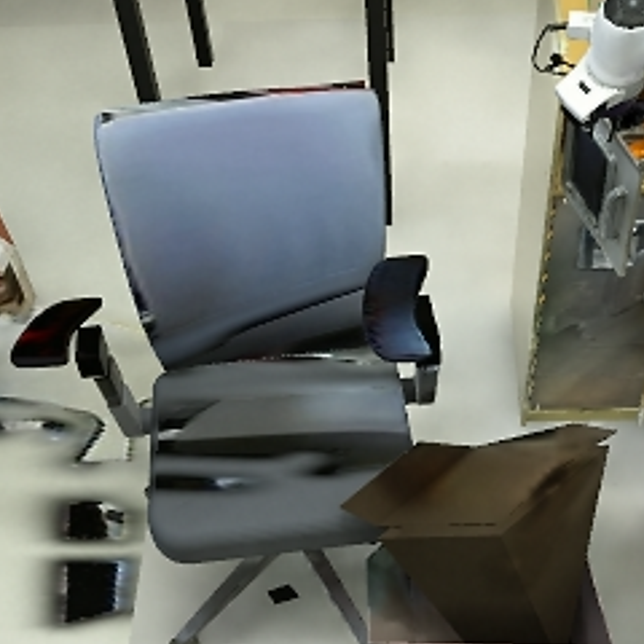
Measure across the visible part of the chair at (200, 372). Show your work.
Physical size ≈ 76.5 cm
Edge pixels: (10, 364), (437, 382)
Size in the image = √((437 − 10)² + (382 − 364)²) = 427 px
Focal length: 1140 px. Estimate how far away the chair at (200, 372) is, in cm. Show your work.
Depth = focal length × physical size ÷ size in the image = 1140 × 76.5 ÷ 427 = 204.2 cm
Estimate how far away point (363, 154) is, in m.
1.910
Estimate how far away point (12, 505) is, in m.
2.633
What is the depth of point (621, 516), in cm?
254.6
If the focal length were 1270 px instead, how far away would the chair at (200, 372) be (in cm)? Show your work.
Depth = focal length × physical size ÷ size in the image = 1270 × 76.5 ÷ 427 = 227.5 cm
